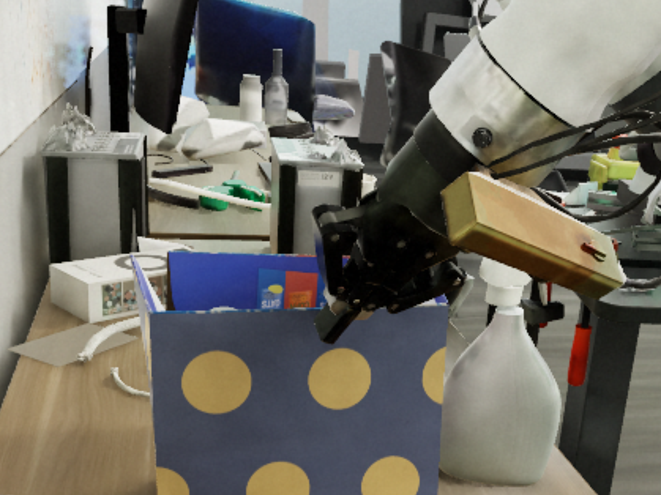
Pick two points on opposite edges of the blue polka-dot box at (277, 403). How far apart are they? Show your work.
Physical size ≈ 23.6 cm
Edge pixels: (151, 412), (443, 393)
Size in the image = √((443 - 151)² + (412 - 393)²) = 293 px
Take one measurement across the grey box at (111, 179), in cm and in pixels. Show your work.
Physical size ≈ 15.3 cm
Edge pixels: (44, 184), (148, 177)
Size in the image = √((148 - 44)² + (184 - 177)²) = 104 px
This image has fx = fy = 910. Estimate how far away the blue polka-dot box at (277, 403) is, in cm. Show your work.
Distance from the camera = focal length × physical size / size in the image = 910 × 23.6 / 293 = 73.3 cm
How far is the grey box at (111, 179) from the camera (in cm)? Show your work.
Distance from the camera = focal length × physical size / size in the image = 910 × 15.3 / 104 = 133.9 cm
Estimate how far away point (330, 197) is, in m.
1.510
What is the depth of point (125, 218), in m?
1.421
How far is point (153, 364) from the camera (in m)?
0.689
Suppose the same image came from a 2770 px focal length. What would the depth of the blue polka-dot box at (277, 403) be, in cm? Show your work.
Distance from the camera = focal length × physical size / size in the image = 2770 × 23.6 / 293 = 223.1 cm
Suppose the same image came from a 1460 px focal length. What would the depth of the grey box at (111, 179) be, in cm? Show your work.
Distance from the camera = focal length × physical size / size in the image = 1460 × 15.3 / 104 = 214.8 cm
